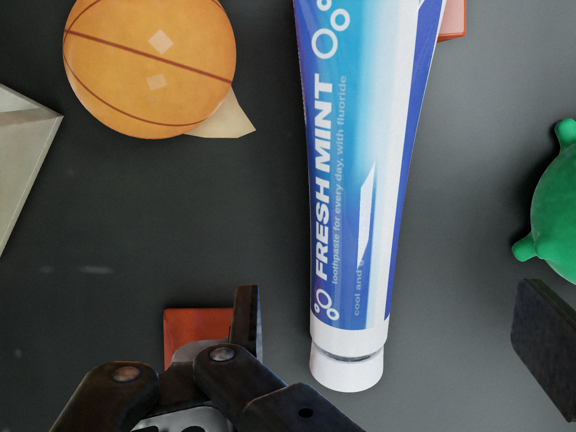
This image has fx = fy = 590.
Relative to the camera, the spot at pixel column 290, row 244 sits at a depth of 27 centimetres.
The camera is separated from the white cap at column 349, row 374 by 25 centimetres.
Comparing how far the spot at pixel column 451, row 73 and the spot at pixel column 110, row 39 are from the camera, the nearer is the spot at pixel column 110, row 39.
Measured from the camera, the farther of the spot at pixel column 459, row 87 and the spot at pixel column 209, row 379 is the spot at pixel column 459, row 87.
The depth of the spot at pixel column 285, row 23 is 25 centimetres.
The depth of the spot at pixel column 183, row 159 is 26 centimetres.
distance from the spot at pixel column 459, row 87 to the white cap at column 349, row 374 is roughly 13 centimetres
